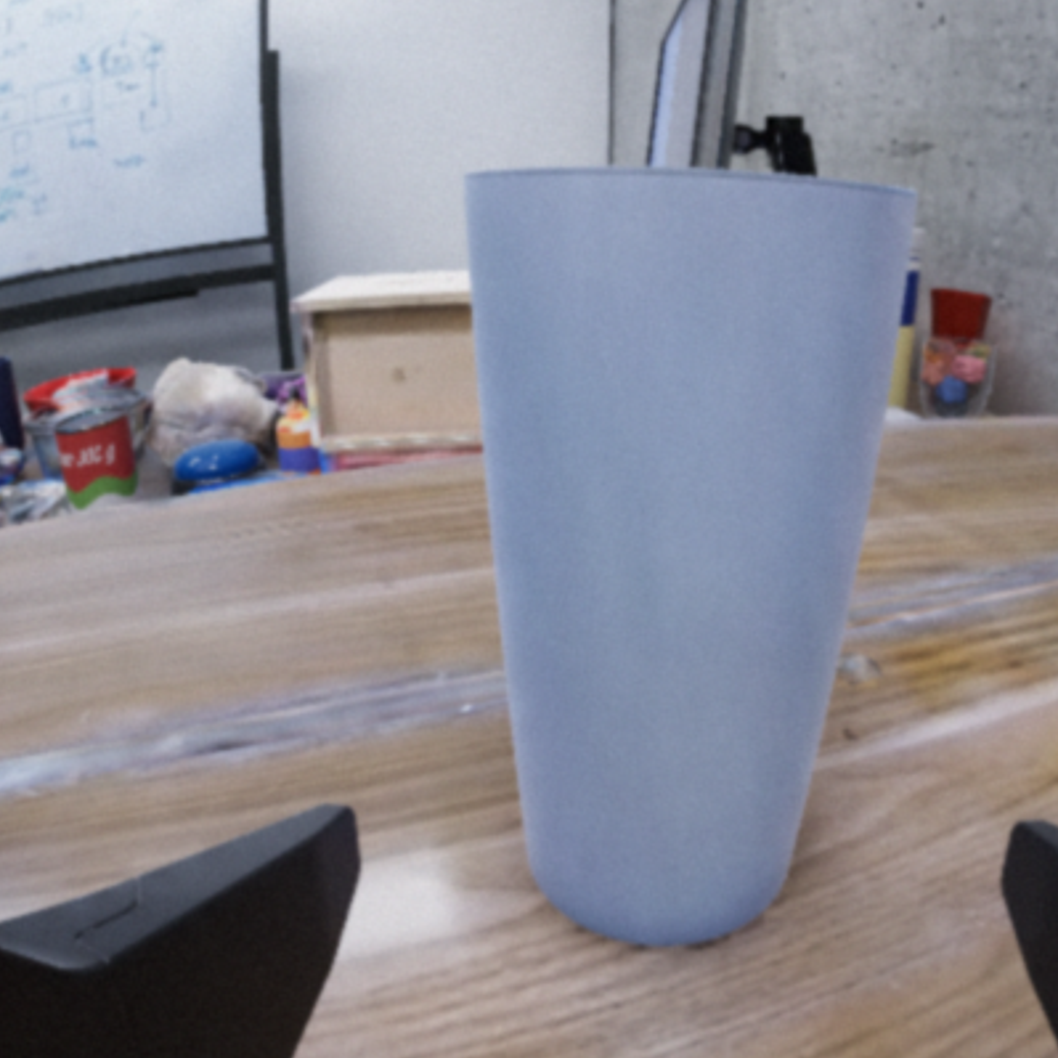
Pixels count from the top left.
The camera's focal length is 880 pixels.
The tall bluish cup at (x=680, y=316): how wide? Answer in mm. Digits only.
71
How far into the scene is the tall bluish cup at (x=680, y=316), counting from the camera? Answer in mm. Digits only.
127
